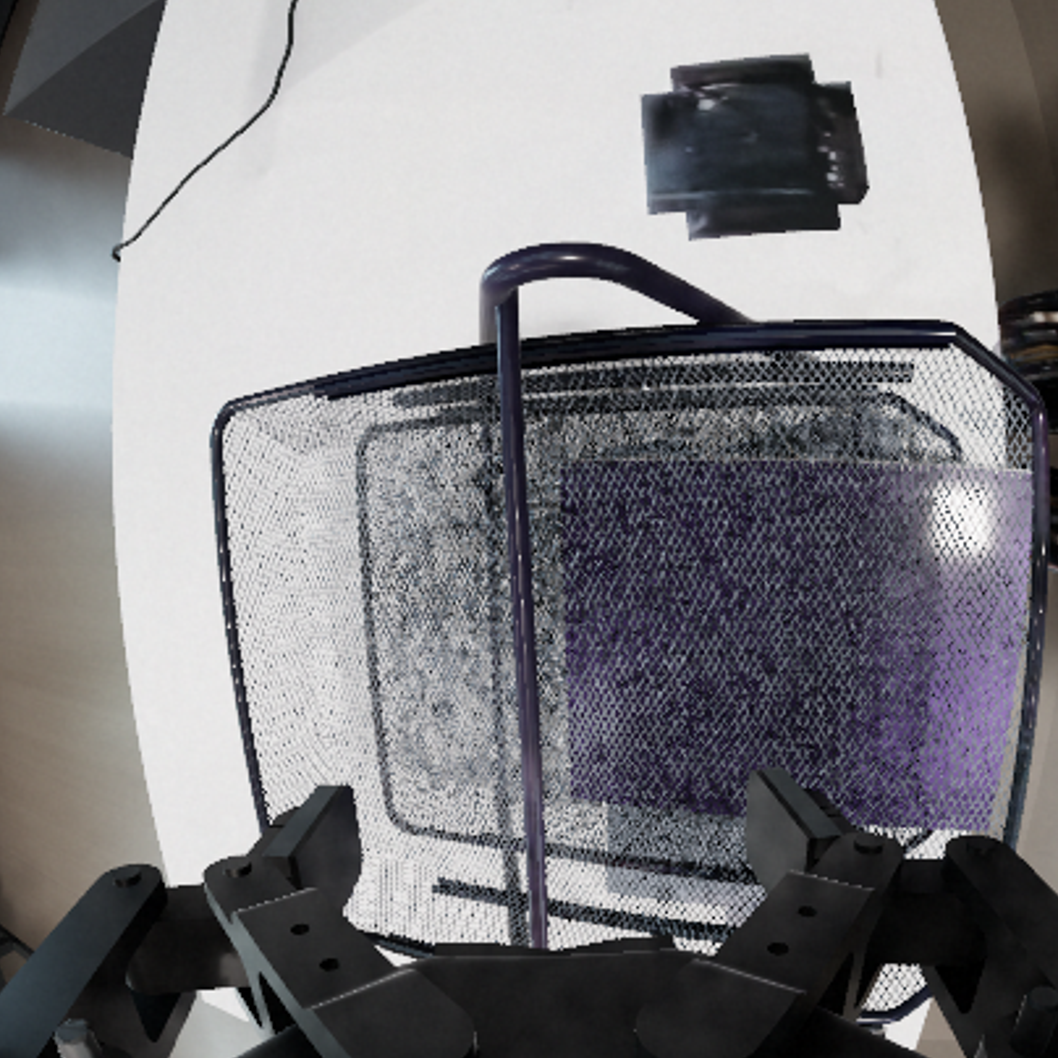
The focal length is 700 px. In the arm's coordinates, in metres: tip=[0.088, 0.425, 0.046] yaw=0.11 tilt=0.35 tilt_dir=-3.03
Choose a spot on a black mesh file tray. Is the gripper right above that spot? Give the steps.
Black mesh file tray: pixel (564, 260)
Spot straight below the gripper: (667, 671)
Gap right in the image ≈ -0.006 m
Gap up in the image ≈ 0.134 m
Image right, in the arm's axes = (cos(yaw), sin(yaw)) = (cos(0.11), sin(0.11)) = (0.994, 0.110)
Image up, in the arm's axes = (-sin(yaw), cos(yaw)) = (-0.110, 0.994)
Move = gap right × image right + gap up × image up = -0.006 × (0.994, 0.110) + 0.134 × (-0.110, 0.994) = (-0.021, 0.133) m
New position = tip + move = (0.088, 0.425) + (-0.021, 0.133) = (0.067, 0.558) m
Length of the move = √((-0.021)² + 0.133²) = 0.135 m
Lined up (within 0.02 m)? 0.135 ≥ 0.02, so no
